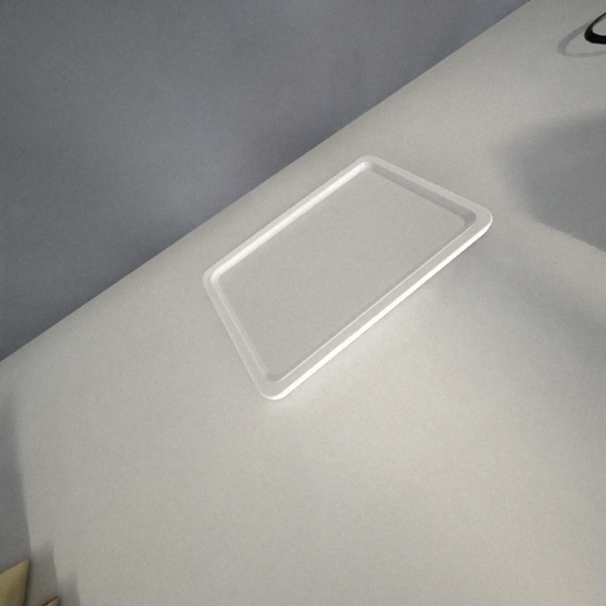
The spot at pixel <40, 462> and the spot at pixel <81, 127> differ in depth, and the closer of them is the spot at pixel <81, 127>.
The nearer to the camera, of the white lid located at <276, 275> and the spot at pixel <328, 100>, is the white lid located at <276, 275>.
The segment joining the white lid located at <276, 275> and the spot at pixel <214, 236> has a length of 15.2 centimeters.
From the viewpoint of this photo, the spot at pixel <214, 236> is 30.3 centimeters away.
Compared with the spot at pixel <287, 60>, the spot at pixel <494, 104> is farther from the lens by 4.2 centimeters.
In this image, the depth of the spot at pixel <511, 178> is roughly 22.2 centimeters.
The spot at pixel <287, 60> and the spot at pixel <81, 127> sit about 25.8 centimeters from each other.
